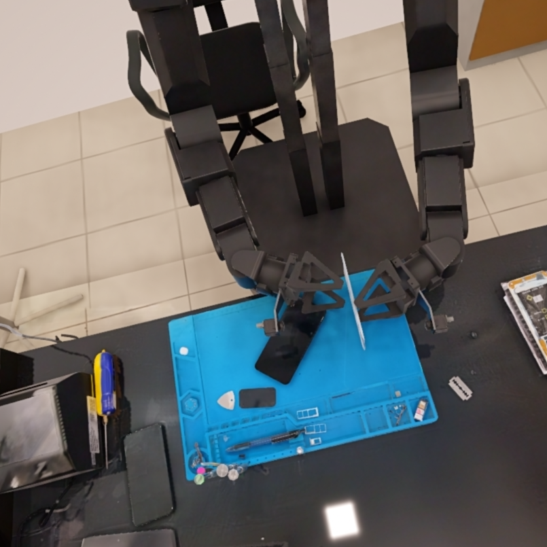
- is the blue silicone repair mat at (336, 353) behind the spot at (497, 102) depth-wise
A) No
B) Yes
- A) No
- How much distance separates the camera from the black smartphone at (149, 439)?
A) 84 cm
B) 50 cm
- A) 84 cm
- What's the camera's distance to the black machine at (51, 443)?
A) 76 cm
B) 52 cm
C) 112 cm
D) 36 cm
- A) 76 cm
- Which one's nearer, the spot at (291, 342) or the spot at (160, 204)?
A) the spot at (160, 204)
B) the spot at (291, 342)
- B) the spot at (291, 342)
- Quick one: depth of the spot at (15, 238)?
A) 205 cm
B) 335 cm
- A) 205 cm
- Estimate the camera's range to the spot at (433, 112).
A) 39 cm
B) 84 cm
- B) 84 cm
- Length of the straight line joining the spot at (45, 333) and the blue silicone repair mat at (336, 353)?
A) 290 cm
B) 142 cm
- B) 142 cm
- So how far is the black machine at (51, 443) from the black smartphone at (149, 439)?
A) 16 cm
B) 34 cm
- A) 16 cm
